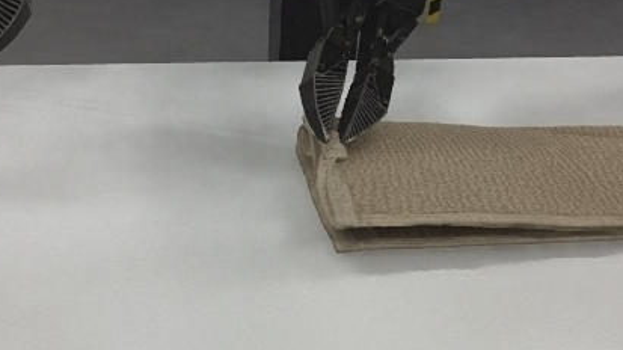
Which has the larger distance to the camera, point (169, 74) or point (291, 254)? point (169, 74)
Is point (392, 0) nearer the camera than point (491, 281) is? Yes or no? no
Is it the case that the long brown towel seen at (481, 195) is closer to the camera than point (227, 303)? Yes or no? no
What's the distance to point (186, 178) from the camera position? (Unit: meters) approx. 0.53 metres
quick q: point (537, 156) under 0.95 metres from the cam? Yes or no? yes
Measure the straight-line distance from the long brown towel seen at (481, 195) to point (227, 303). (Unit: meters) approx. 0.21 metres
